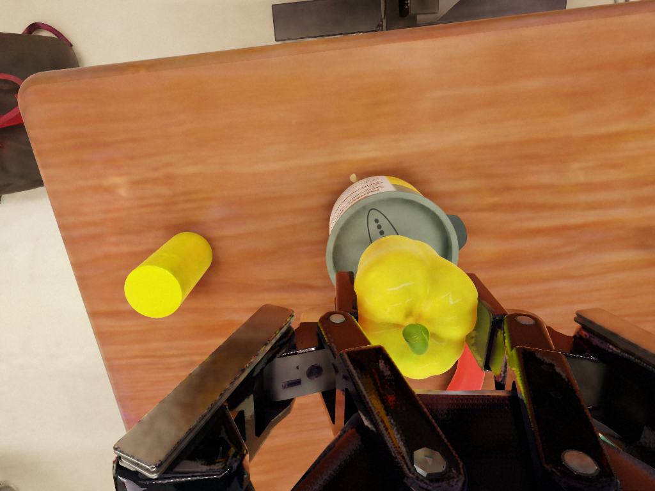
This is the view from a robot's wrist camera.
Of the pair the spot at x=284, y=4 and the spot at x=547, y=65, the one farther out is the spot at x=284, y=4.
Between the spot at x=282, y=384 and the spot at x=646, y=6, the one that comes first in depth is the spot at x=282, y=384.
The z-distance from the camera to the yellow block at x=167, y=275 is 206 millimetres.
The photo places the spot at x=211, y=248 at a depth of 263 millimetres.
